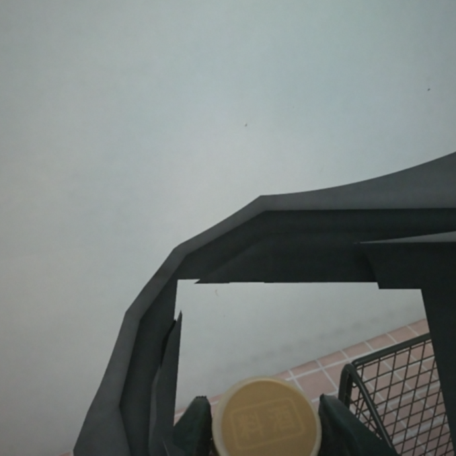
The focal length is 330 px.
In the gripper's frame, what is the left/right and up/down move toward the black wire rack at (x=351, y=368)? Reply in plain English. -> The alignment correction needed for the black wire rack at (x=351, y=368) in the end effector's frame is 2.2 inches to the right and 0.8 inches down.
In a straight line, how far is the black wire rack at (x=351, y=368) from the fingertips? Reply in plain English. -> The gap from the gripper tips to the black wire rack is around 3.8 inches.
